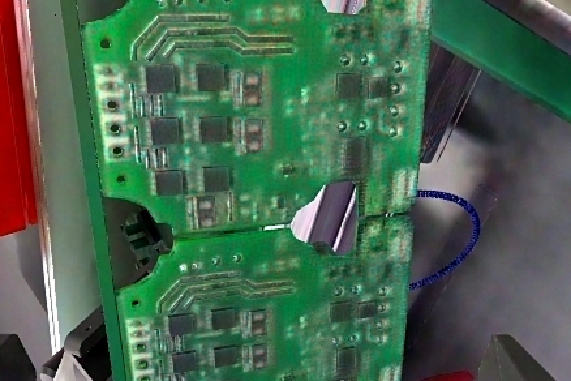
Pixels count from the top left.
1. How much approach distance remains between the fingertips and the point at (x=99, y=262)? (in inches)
1.1 inches
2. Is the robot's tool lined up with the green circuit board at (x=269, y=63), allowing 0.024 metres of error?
no
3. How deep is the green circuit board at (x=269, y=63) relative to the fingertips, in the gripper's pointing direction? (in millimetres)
53 millimetres
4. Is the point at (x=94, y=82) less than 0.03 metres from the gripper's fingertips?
no
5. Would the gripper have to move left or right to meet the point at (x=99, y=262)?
left
